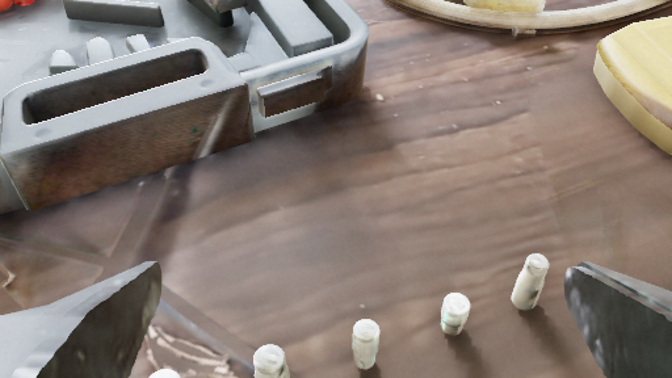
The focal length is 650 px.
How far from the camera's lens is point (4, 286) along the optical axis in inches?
8.95

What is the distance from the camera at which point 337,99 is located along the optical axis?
288 mm

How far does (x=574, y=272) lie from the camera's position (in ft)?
0.376

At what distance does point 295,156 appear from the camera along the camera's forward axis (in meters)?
0.270

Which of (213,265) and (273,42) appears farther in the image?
(273,42)

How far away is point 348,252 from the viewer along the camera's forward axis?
0.237 m

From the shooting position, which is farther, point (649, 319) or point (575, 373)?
point (575, 373)

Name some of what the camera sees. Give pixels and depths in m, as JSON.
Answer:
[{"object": "yellow power strip", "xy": [629, 99], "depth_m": 0.278}, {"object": "cream power cable", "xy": [600, 16], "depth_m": 0.328}, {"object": "small white cylinder", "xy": [533, 288], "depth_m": 0.211}]

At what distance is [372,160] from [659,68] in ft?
0.411

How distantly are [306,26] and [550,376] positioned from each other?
0.180m

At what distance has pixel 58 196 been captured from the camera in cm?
25.0

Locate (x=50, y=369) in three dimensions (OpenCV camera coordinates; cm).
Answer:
(-3.2, 2.0, 7.3)

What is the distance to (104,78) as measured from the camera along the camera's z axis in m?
0.260

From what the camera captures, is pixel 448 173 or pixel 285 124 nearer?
pixel 448 173

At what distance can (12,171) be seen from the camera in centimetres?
23.3

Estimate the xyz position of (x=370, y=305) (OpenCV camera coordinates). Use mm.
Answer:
(12, 39, 222)

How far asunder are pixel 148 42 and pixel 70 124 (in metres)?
0.093

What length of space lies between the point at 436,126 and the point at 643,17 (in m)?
0.143
